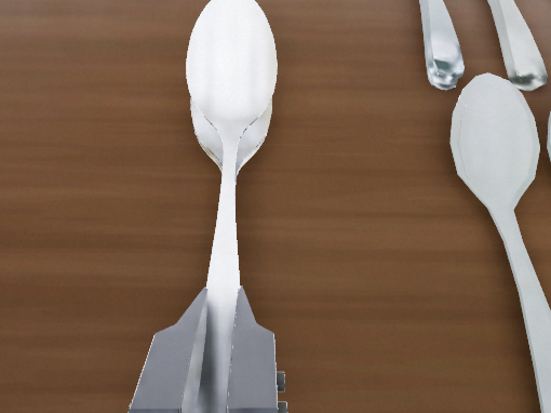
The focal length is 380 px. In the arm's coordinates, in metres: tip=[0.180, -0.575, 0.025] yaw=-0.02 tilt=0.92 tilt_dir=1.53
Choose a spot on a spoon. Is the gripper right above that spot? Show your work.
Spoon: at (523, 72)
Going straight down, the gripper lands at: (225, 295)
Gap right in the image: about 0.181 m
Gap up in the image: about 0.141 m
Image right, in the arm's axes = (cos(yaw), sin(yaw)) = (cos(-0.02), sin(-0.02)) = (1.000, -0.020)
Image up, in the arm's axes = (-sin(yaw), cos(yaw)) = (0.020, 1.000)
Move = gap right * image right + gap up * image up = 0.181 * (1.000, -0.020) + 0.141 * (0.020, 1.000) = (0.184, 0.137) m
Target = tip + move = (0.180, -0.575) + (0.184, 0.137) = (0.364, -0.438) m
Length of the move = sqrt(0.184^2 + 0.137^2) = 0.229 m
Lined up (within 0.02 m)? 0.229 >= 0.02, so no
